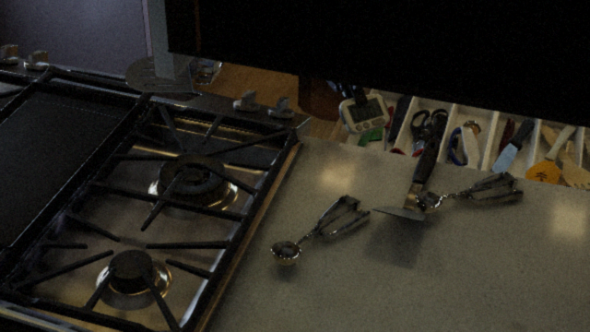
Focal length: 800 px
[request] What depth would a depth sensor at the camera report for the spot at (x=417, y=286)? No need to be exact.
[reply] Around 1.2 metres.
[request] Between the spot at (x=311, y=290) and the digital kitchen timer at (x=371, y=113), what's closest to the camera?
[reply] The spot at (x=311, y=290) is the nearer one.
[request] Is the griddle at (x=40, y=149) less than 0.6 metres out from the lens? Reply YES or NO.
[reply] NO.
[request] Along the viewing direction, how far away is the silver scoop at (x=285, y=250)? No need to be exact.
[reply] Its depth is about 1.2 metres.
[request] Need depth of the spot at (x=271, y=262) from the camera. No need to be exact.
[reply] It's about 1.2 metres away.
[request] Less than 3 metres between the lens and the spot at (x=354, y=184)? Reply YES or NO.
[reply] YES.
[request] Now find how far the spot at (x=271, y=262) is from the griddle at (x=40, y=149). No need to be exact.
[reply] Around 0.4 metres, point to point.
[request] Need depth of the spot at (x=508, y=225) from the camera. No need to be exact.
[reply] Approximately 1.3 metres.
